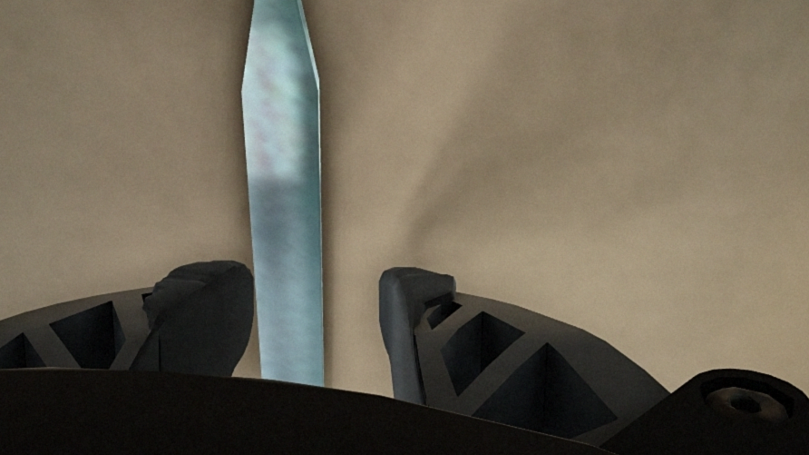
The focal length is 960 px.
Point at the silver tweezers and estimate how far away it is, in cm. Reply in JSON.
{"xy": [276, 24], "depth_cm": 12.0}
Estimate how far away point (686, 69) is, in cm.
12.8
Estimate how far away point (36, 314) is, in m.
0.10
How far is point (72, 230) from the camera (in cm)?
13.7
